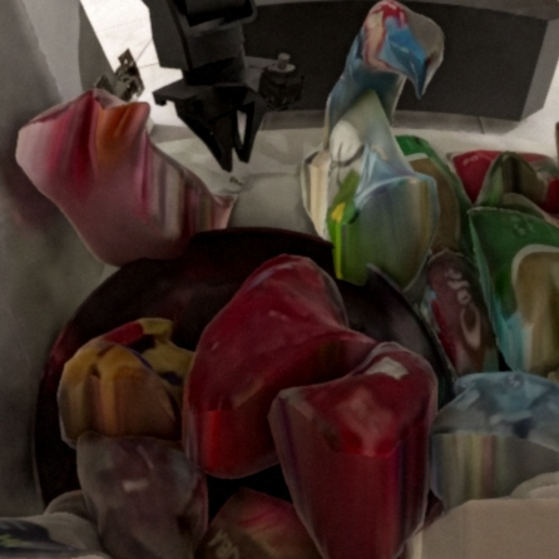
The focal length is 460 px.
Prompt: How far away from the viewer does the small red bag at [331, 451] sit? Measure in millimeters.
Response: 180

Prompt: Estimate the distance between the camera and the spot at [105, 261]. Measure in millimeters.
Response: 375

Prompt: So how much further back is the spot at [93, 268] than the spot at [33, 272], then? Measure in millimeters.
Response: 90

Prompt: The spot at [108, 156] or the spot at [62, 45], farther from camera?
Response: spot at [62, 45]

